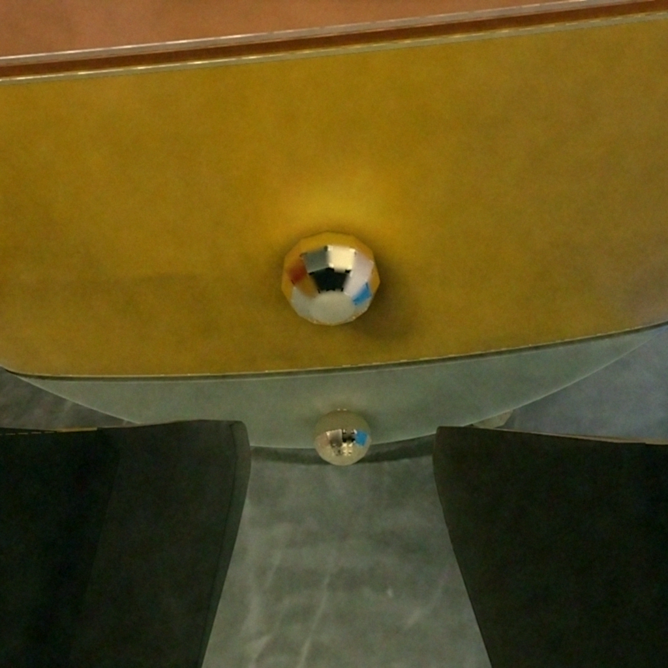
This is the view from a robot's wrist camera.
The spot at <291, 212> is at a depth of 7.6 centimeters.
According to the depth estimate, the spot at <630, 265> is 9.6 centimeters from the camera.
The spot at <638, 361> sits 22.5 centimeters from the camera.
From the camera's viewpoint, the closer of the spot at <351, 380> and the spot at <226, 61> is the spot at <226, 61>.
